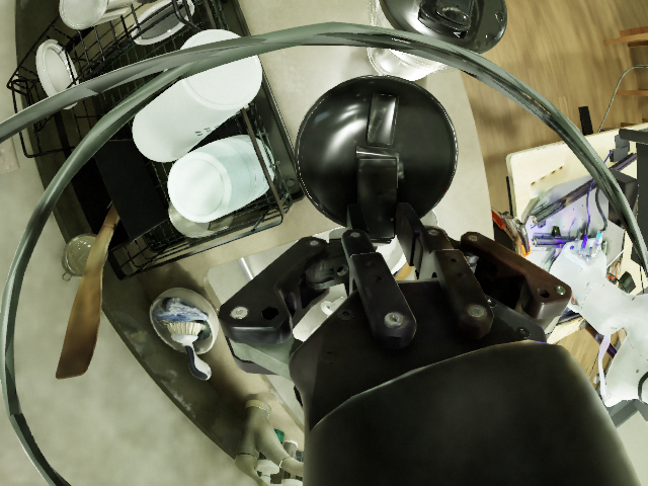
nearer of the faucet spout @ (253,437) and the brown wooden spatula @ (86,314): the brown wooden spatula
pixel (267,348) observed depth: 3.2 inches
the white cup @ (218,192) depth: 9.4 inches
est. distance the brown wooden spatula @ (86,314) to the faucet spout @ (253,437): 17.0 inches
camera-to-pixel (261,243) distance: 16.6 inches
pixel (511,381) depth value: 1.3 inches
